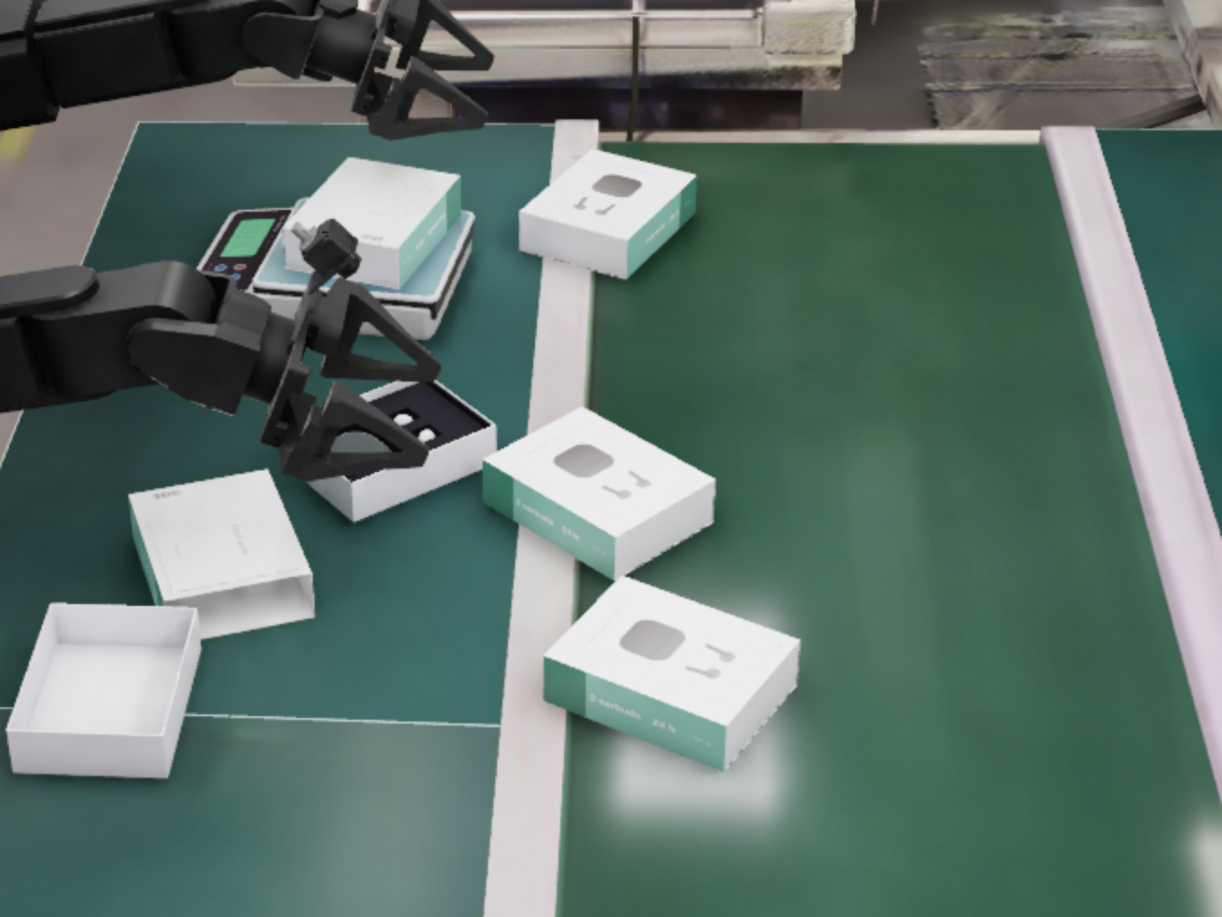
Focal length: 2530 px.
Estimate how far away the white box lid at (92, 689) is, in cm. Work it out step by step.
Actual size ≈ 10.4 cm
Edges: (20, 687), (189, 693)
Size in pixels = sqrt((189 - 20)^2 + (693 - 687)^2) = 169 px
Distance from the camera = focal length * actual size / size in pixels = 2530 * 10.4 / 169 = 155.7 cm
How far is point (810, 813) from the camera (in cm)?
148.6
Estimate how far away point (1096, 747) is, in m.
1.526
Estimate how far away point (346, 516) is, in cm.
175.5
